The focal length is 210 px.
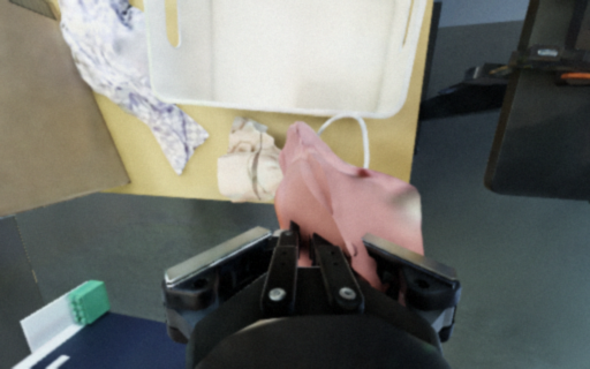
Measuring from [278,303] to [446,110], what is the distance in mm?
872

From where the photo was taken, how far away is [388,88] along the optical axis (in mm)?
343

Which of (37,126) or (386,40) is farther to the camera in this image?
(37,126)

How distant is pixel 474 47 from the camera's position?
1003mm

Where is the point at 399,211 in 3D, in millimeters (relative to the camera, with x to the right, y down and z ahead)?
(71, 19, 145)

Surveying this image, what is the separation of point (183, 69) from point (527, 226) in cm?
168.6

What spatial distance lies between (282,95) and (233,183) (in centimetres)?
21.4

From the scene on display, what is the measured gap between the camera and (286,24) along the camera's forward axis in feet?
1.368

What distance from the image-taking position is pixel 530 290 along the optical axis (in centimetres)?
120.6

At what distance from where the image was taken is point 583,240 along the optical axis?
3.604 feet

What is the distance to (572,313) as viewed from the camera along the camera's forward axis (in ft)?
3.908

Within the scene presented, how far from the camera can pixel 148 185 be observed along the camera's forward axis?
0.582 meters

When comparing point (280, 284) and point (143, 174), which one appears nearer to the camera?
point (280, 284)

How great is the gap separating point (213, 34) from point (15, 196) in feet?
1.574

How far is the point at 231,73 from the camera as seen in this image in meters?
0.463

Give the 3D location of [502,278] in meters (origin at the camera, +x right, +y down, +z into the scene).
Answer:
(1.198, 0.541, 1.221)

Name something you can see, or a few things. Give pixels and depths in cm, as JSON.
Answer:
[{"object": "cream clothing", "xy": [241, 175], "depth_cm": 41.6}]

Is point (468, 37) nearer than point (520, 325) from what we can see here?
Yes
